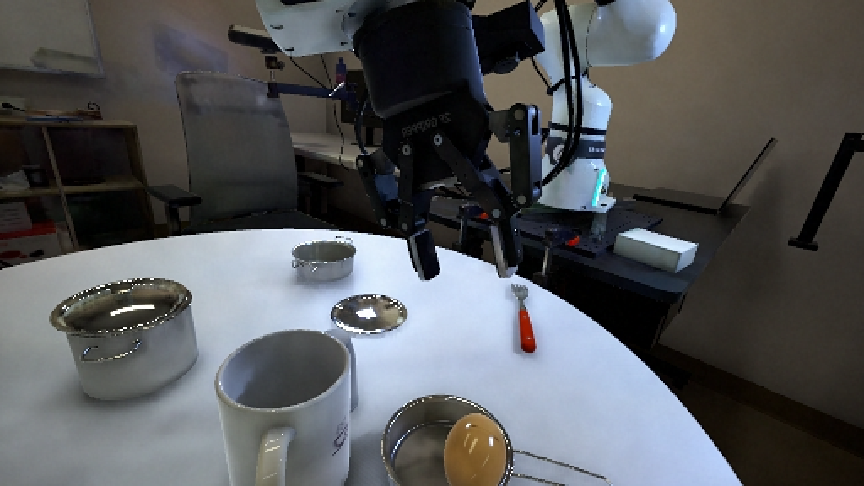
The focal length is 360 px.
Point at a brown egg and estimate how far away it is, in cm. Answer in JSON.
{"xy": [481, 436], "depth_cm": 25.4}
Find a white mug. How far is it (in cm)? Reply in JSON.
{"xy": [291, 412], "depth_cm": 20.1}
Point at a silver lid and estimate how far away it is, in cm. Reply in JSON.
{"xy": [368, 321], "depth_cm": 45.7}
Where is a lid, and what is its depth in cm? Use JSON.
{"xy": [130, 309], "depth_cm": 31.8}
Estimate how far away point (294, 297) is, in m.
0.50
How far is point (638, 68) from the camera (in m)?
1.49
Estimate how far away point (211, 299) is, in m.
0.48
